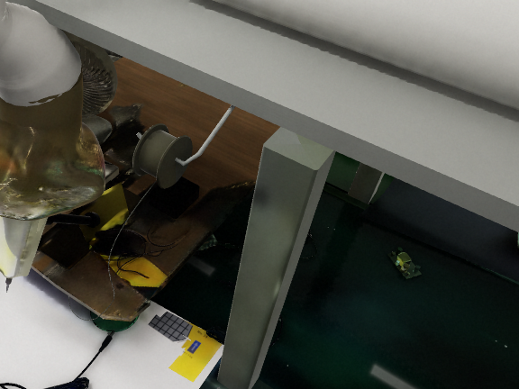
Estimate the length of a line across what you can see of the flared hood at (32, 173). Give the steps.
Real span ≈ 12.9 cm
Edges: (12, 104), (45, 217)
Apparent span = √((45 − 12)² + (217 − 104)²) = 118 px
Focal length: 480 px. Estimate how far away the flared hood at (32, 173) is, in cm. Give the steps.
Distance from the camera = focal length × real span / apparent span = 480 × 12.9 / 118 = 52.5 cm
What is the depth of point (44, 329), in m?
0.733
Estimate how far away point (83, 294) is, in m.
0.685
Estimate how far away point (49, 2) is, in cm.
48.7
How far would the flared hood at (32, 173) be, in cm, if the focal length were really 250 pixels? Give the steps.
Distance from the camera = focal length × real span / apparent span = 250 × 12.9 / 118 = 27.3 cm
